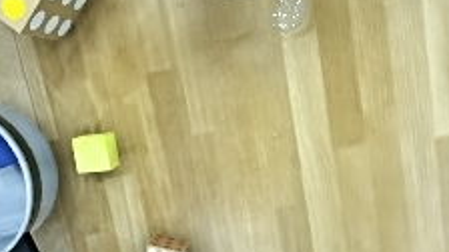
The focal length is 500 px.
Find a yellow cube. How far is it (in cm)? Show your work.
Position in the image: (91, 151)
Edge pixels: (74, 156), (116, 149)
Size in the image = sqrt((116 - 74)**2 + (156 - 149)**2) = 43 px
Physical size ~ 3.2 cm
Depth = focal length * physical size / size in the image = 500 * 3.2 / 43 = 37.2 cm
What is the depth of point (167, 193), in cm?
41.1
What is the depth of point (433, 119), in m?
0.39
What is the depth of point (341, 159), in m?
0.40
